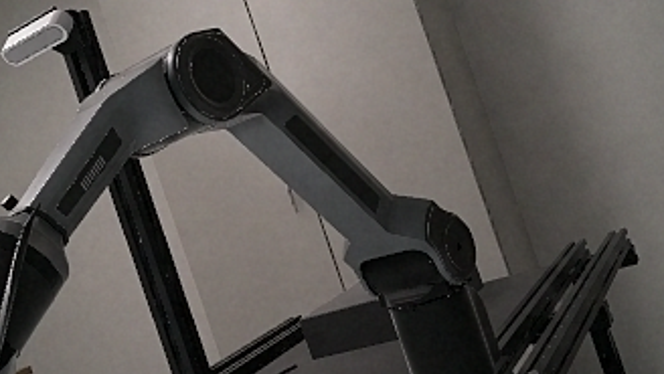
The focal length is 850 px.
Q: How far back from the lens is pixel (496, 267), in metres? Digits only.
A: 2.20
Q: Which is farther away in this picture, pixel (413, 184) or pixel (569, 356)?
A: pixel (413, 184)
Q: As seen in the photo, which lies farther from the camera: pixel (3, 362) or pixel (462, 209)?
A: pixel (462, 209)
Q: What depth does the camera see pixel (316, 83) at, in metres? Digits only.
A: 2.30
